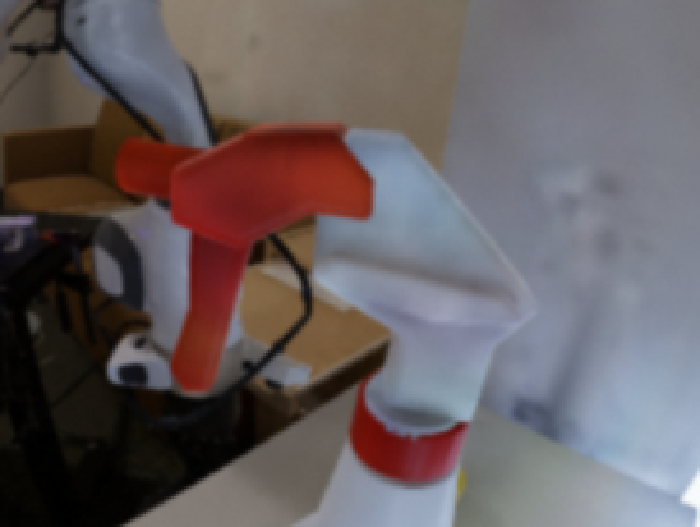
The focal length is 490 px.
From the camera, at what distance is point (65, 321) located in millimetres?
903

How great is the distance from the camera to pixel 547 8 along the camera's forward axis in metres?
0.368

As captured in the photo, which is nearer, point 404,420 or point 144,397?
point 404,420

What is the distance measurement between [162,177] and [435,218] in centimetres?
6.0

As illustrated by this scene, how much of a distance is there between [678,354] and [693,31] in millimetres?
278

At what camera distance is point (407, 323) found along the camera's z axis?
0.358 ft

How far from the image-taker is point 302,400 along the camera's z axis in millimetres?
1048

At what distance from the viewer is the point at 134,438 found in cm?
136.3

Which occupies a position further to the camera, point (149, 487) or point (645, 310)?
point (149, 487)

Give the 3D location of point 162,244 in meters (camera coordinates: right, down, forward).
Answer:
(-0.151, -0.015, 0.374)

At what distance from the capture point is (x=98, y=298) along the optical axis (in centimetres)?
135.8

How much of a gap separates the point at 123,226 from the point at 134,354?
118mm

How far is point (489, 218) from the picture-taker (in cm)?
45.9

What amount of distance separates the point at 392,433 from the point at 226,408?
0.368 m

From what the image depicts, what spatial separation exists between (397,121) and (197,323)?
1.371 metres

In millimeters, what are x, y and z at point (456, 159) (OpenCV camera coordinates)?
(104, -102, 467)

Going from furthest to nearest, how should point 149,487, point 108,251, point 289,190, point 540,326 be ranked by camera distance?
1. point 149,487
2. point 540,326
3. point 108,251
4. point 289,190

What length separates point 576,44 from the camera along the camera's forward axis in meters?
0.362

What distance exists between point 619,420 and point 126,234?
0.498 metres

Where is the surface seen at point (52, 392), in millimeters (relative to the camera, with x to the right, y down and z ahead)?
(-1048, 448, 1464)

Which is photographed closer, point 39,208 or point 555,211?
point 555,211

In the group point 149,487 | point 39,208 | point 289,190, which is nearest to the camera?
point 289,190

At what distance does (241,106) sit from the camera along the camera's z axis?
1.833m
